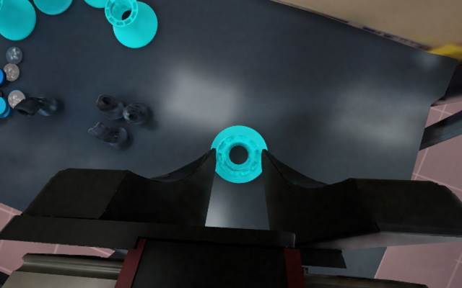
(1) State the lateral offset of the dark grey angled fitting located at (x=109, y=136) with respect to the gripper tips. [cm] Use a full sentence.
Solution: To line the gripper up with the dark grey angled fitting located at (x=109, y=136), it needs to move 15.8 cm left.
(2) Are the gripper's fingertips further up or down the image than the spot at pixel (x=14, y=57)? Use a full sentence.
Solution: The gripper's fingertips are further down in the image.
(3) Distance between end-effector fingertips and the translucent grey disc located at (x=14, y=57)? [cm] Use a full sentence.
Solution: From the fingertips, the distance to the translucent grey disc located at (x=14, y=57) comes to 35.3 cm.
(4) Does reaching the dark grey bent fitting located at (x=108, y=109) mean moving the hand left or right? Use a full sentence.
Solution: In this image, the dark grey bent fitting located at (x=108, y=109) sits on the gripper's left.
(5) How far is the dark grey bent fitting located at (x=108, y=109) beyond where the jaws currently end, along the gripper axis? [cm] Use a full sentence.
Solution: Ignoring sideways offset, the dark grey bent fitting located at (x=108, y=109) is ahead of the fingertips along the gripper's axis by 5.1 cm.
